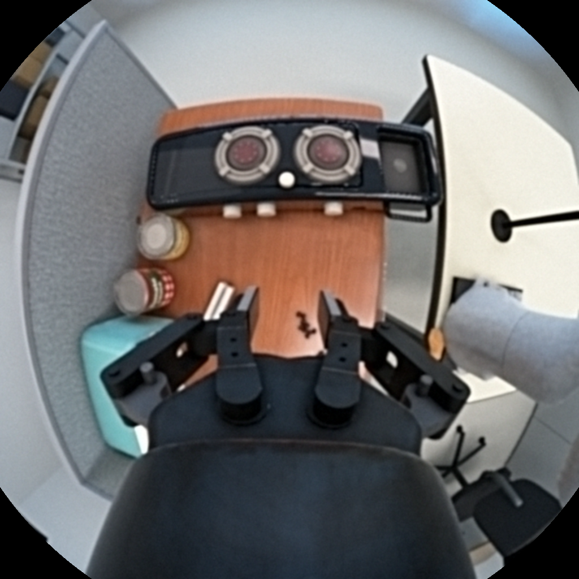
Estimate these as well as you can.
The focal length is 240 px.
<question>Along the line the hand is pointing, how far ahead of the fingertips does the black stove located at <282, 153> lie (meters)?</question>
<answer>0.199 meters</answer>
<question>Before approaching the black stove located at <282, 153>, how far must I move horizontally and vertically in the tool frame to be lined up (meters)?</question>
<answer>left by 0.011 meters, up by 0.131 meters</answer>
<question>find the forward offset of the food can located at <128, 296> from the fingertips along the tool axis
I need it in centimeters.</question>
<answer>13.4 centimeters</answer>
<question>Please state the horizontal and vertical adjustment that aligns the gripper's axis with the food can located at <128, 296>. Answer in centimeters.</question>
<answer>left by 23.7 centimeters, down by 5.2 centimeters</answer>
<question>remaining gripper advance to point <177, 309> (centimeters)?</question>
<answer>20.1 centimeters</answer>
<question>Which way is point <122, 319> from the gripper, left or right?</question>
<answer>left</answer>
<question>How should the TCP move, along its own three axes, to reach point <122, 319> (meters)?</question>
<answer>left by 0.265 meters, down by 0.094 meters, forward by 0.136 meters</answer>
